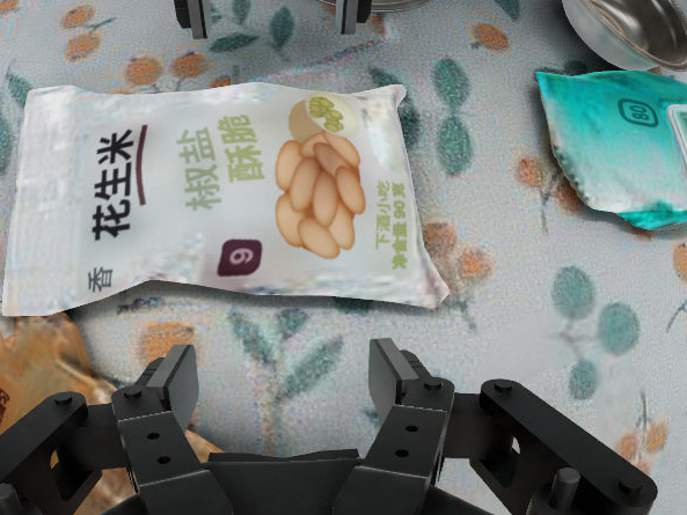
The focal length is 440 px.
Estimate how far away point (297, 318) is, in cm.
19.7
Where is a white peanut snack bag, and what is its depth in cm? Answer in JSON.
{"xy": [278, 175], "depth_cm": 16.6}
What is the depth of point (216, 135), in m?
0.17
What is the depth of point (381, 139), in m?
0.18
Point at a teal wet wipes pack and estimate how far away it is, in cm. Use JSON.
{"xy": [681, 141], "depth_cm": 18.7}
